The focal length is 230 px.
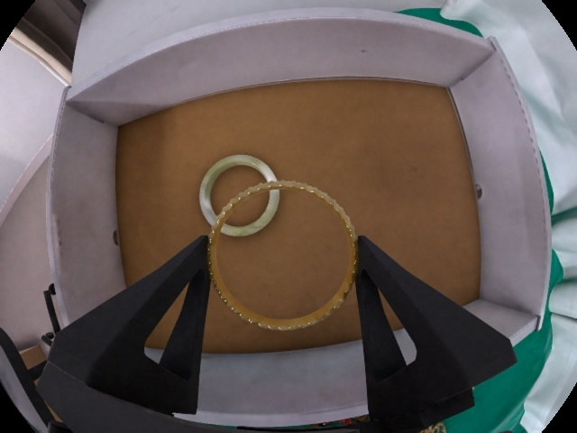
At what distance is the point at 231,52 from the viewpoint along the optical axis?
16.3cm

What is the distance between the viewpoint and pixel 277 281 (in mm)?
225

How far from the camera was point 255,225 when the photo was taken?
21.1 centimetres

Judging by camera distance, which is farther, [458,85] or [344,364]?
[458,85]

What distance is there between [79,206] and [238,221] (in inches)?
7.01

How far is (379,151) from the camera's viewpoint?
227mm

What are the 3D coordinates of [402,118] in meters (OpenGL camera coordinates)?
(0.133, 0.114, -0.228)

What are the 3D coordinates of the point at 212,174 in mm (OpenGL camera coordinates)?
(-74, 41, -213)

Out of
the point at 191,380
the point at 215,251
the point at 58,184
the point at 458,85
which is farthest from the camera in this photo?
the point at 458,85

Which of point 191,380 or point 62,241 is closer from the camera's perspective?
point 191,380

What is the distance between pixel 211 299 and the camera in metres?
0.23

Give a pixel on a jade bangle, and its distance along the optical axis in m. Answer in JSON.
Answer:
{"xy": [247, 160], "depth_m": 0.212}

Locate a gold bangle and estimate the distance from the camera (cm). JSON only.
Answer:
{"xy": [353, 253], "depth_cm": 9.6}

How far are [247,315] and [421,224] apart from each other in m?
0.21

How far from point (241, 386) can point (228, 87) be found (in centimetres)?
30.3

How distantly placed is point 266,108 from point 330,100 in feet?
0.23

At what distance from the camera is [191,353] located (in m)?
0.07

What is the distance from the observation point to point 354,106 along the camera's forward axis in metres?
0.23

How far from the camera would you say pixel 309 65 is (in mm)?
199
